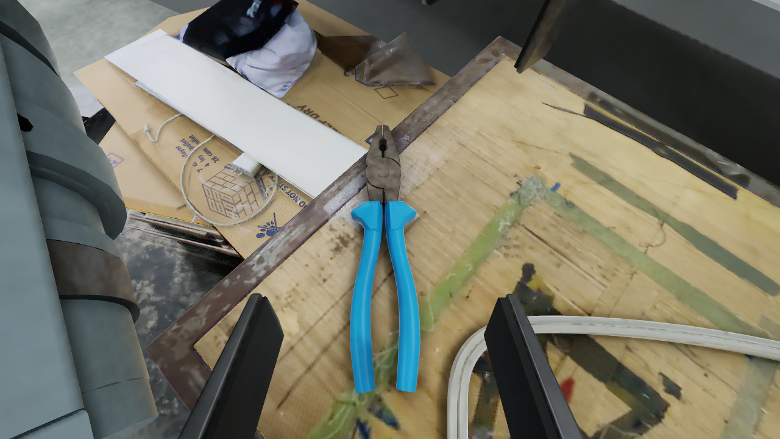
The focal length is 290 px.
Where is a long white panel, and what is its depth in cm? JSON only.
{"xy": [269, 121], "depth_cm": 54.2}
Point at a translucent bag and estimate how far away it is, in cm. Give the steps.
Pixel: (384, 63)
Endpoints: (372, 86), (420, 58)
Size in pixels = sqrt((420 - 372)^2 + (86 - 58)^2) = 56 px
Physical size: about 11.6 cm
Depth = focal length * physical size / size in pixels = 290 * 11.6 / 56 = 60.1 cm
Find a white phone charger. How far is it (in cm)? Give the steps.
Pixel: (245, 160)
Endpoints: (235, 160), (259, 176)
Size in pixels = sqrt((259 - 235)^2 + (176 - 160)^2) = 29 px
Physical size: about 4.9 cm
Depth = focal length * physical size / size in pixels = 290 * 4.9 / 29 = 49.0 cm
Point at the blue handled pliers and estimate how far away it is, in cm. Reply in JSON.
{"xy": [384, 169], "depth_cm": 24.5}
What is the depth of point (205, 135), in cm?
56.9
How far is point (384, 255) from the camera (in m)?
0.229
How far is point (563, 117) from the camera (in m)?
0.286
